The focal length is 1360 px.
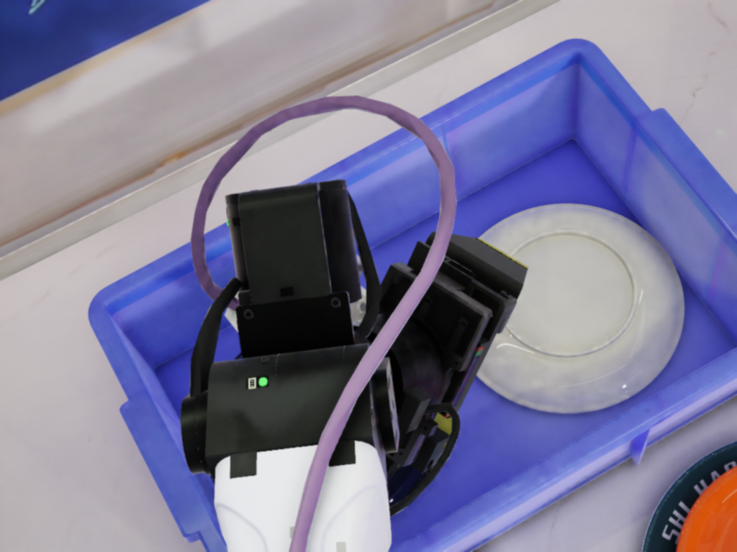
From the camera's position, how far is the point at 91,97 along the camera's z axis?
90.2 cm

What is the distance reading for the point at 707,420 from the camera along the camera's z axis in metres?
0.850

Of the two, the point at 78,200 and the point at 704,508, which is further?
the point at 78,200

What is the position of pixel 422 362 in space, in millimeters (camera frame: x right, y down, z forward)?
(27, 43, 672)

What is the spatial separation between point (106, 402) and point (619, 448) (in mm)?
337

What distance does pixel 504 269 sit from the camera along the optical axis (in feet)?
2.364

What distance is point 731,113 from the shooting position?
3.113 feet

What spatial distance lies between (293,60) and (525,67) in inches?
7.47

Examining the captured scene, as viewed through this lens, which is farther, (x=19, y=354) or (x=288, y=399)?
(x=19, y=354)

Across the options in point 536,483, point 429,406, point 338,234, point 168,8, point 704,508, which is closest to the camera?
point 338,234

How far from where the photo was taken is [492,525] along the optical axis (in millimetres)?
807

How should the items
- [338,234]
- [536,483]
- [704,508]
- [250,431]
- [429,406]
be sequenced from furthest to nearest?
[704,508] > [536,483] > [429,406] > [338,234] > [250,431]

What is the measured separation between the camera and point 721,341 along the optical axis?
86.5cm

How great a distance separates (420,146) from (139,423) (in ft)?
0.812

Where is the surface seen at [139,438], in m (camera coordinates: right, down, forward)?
(-0.131, 0.093, 0.778)

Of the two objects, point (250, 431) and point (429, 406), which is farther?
point (429, 406)

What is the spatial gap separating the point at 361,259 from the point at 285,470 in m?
0.173

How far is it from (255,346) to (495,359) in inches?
11.74

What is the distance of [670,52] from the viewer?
38.50 inches

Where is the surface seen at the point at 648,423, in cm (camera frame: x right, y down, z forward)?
(15.5, 8.2, 75.1)

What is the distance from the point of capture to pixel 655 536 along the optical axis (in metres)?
0.800

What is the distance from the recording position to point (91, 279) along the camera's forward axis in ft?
3.107

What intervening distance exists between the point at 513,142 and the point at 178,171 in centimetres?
24.6
